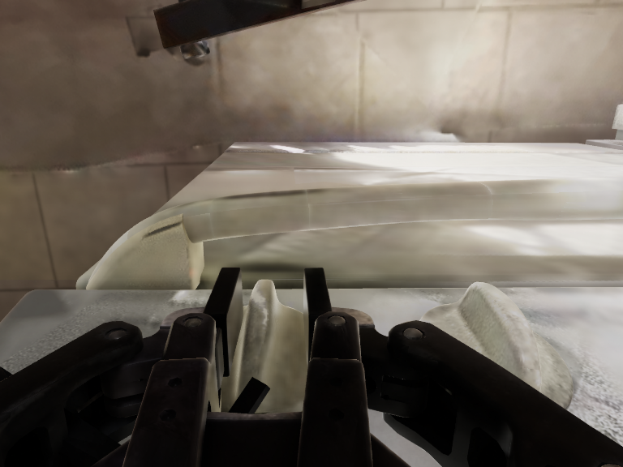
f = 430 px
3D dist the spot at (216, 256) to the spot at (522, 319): 17.0 centimeters
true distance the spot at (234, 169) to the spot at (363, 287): 38.7 centimeters
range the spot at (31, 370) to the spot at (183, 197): 33.4 centimeters
